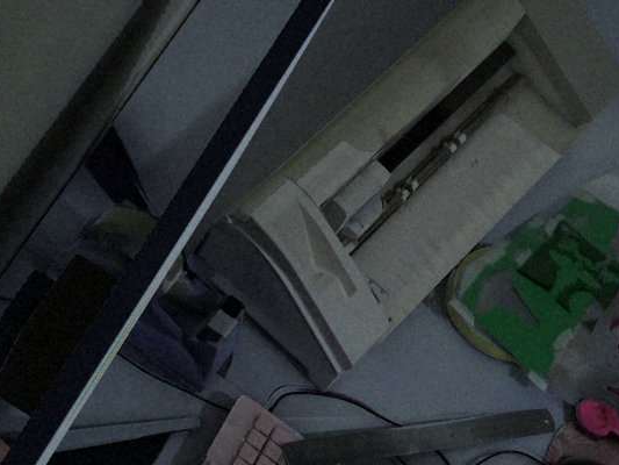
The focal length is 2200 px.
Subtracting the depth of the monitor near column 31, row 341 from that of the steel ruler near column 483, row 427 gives 0.53 m.
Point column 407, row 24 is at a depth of 2.54 m.
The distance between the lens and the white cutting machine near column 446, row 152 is 2.40 m.
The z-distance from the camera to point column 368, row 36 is 2.51 m.
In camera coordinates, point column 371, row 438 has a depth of 2.22 m.
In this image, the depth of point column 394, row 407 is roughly 2.27 m.
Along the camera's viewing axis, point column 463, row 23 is 2.40 m out.
